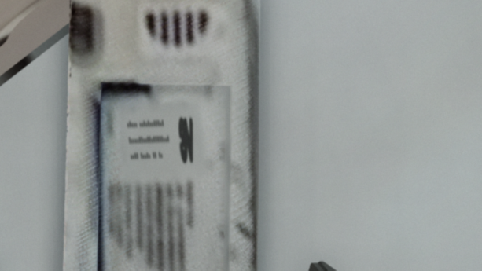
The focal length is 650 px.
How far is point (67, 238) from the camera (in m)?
0.17
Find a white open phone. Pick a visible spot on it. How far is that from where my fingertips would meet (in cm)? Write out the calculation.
Where the fingertips would meet: at (149, 255), depth ≈ 14.2 cm
White open phone: at (202, 20), depth ≈ 17.2 cm
Ahead = object depth - fingertip depth = 17.2 - 14.2 = 3.0 cm
Right of the fingertips ≈ 1.3 cm
Down from the fingertips ≈ -5.5 cm
Distance = √(ahead² + right² + down²) = √(3.0² + 1.3² + (-5.5)²) = 6.4 cm
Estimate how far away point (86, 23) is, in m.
0.17
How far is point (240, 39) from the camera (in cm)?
17.2
